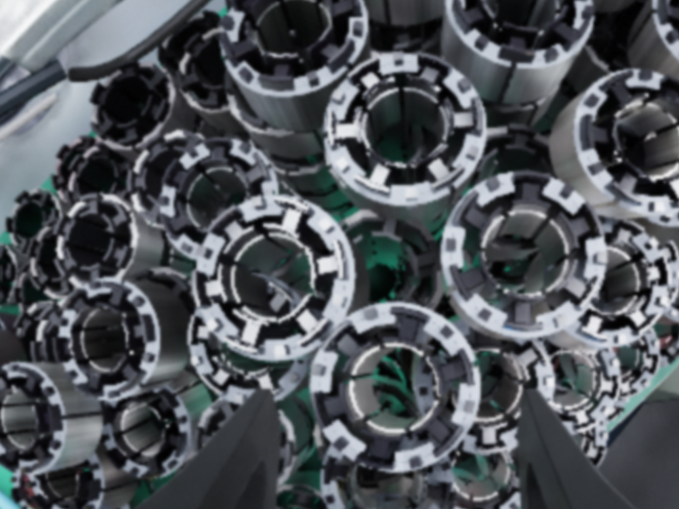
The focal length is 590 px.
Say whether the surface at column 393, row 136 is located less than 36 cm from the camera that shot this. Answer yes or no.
Yes

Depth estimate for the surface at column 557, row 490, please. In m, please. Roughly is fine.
0.08 m

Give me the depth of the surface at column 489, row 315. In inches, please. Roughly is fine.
5 in

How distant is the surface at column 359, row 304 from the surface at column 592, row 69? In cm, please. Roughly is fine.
10 cm

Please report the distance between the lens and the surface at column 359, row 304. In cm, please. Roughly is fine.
14 cm

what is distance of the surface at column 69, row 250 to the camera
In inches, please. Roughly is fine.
8 in

